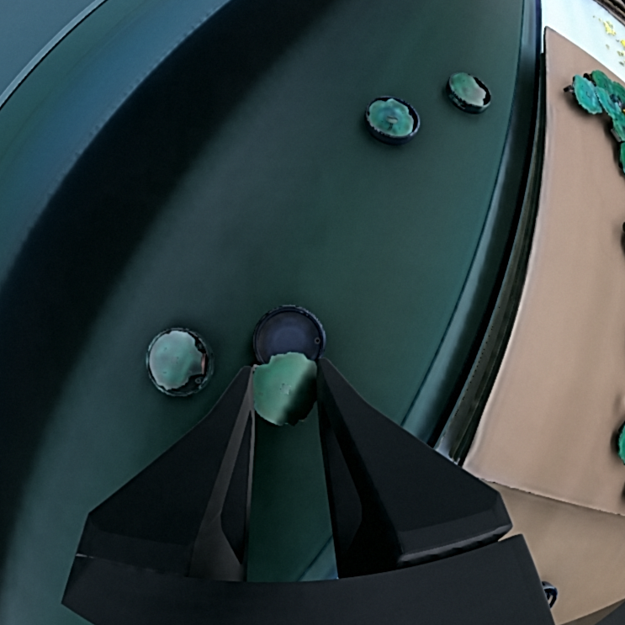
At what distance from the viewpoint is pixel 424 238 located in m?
0.156

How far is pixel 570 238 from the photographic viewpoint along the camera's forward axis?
121mm

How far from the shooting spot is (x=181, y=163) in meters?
0.158

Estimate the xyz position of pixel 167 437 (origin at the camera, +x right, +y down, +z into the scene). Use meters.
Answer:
(-0.065, 0.059, 0.140)

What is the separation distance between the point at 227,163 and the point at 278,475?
153mm

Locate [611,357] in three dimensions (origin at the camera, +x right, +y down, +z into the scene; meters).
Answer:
(0.137, 0.025, 0.114)

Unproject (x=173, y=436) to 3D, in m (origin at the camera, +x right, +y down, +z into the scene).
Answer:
(-0.062, 0.058, 0.140)

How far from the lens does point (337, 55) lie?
0.564 ft

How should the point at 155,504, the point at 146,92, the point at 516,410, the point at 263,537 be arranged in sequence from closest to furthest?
the point at 155,504 → the point at 516,410 → the point at 263,537 → the point at 146,92

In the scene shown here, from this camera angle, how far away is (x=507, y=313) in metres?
0.138

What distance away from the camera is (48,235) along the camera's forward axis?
0.151 meters

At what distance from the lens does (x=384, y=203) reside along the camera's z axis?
158mm

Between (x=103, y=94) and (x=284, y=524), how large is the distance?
0.276m

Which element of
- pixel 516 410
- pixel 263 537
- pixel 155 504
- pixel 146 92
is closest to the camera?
pixel 155 504

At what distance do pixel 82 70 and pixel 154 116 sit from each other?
0.105 meters

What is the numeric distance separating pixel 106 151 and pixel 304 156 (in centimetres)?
11.9

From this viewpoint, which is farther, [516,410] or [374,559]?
[516,410]

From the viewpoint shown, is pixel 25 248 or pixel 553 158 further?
pixel 25 248

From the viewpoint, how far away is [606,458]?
4.25 inches

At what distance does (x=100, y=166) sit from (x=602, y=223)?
274mm

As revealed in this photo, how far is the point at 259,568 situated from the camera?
0.133 m

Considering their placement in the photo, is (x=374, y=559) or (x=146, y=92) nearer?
(x=374, y=559)

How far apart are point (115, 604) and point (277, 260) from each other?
0.459 ft
